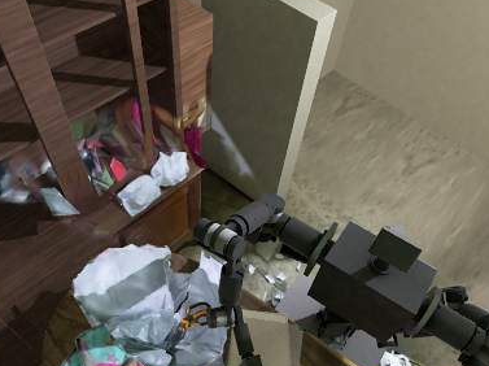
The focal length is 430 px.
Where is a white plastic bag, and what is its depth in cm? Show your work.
Location: (107, 295)
Edge pixels: (75, 299), (172, 270)
Span in the image = √((172 - 75)² + (299 - 270)²) = 101 px
True span ≈ 34.4 cm
Distance = focal length × true span / span in the image = 430 × 34.4 / 101 = 146.5 cm
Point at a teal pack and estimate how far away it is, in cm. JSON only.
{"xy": [103, 344], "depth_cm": 123.1}
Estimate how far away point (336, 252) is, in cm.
124.6
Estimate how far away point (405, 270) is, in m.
1.038
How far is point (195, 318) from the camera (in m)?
1.468
